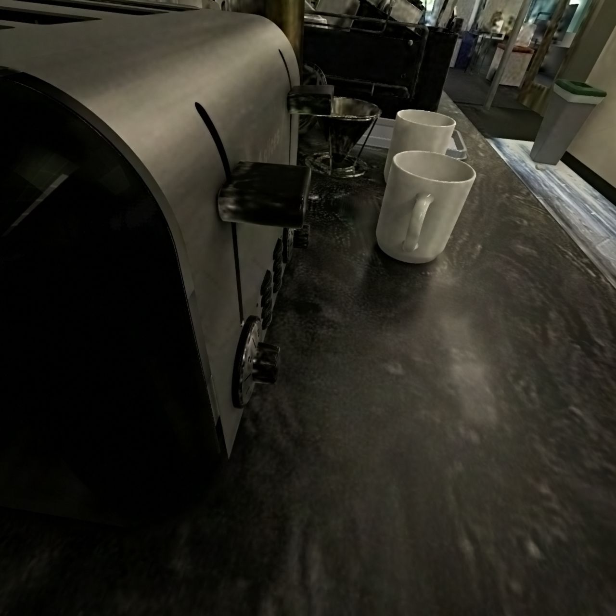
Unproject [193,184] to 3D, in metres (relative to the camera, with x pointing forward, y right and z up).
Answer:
(0.098, -0.032, 0.035)

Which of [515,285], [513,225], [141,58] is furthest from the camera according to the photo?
[513,225]

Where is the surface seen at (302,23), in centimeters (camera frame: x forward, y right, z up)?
(45.3, -0.7, 37.3)

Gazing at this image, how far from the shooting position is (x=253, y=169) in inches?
4.90

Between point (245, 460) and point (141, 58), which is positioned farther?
point (245, 460)

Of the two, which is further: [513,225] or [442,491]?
[513,225]

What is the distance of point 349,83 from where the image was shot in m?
0.95

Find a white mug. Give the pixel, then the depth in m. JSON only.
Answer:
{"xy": [423, 191], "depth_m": 0.308}

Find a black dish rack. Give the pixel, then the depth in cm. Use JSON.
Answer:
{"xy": [360, 73], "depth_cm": 70.5}

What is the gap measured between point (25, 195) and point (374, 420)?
21.1 cm

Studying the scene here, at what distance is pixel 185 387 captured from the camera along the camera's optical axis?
0.410ft

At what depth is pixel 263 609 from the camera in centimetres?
15.4

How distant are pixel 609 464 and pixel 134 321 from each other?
28.5 cm

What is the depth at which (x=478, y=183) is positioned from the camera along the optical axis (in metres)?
0.55

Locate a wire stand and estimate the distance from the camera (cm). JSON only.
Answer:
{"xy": [314, 158], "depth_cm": 56.0}

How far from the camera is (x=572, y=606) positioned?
0.17m

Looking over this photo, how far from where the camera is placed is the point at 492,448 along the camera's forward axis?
0.22 m

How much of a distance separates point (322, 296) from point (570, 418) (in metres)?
0.20

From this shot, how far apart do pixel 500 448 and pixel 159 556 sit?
20.4 centimetres

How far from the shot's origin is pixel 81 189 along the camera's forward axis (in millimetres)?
72
